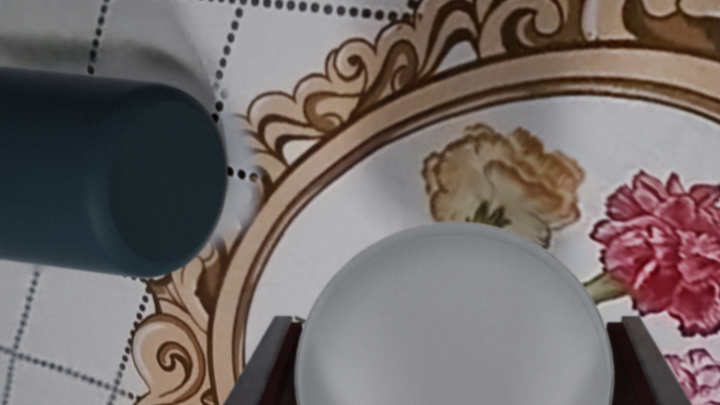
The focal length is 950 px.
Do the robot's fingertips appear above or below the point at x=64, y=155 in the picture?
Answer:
The robot's fingertips appear below the point at x=64, y=155 in the picture.
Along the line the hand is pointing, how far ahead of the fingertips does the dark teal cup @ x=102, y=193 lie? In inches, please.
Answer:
The dark teal cup @ x=102, y=193 is 4.4 in ahead.
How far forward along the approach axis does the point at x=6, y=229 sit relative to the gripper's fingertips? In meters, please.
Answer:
The point at x=6, y=229: 0.126 m.
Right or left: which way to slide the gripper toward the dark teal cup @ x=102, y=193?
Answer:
It's left for the dark teal cup @ x=102, y=193.
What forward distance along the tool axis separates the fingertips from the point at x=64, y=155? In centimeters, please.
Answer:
Roughly 11.5 cm ahead of the tips.
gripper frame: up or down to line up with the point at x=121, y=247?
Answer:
Go down.
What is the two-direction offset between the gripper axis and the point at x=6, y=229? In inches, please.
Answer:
It's 5.8 in left and 0.5 in down.
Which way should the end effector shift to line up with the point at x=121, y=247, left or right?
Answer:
Left, judging by the image.
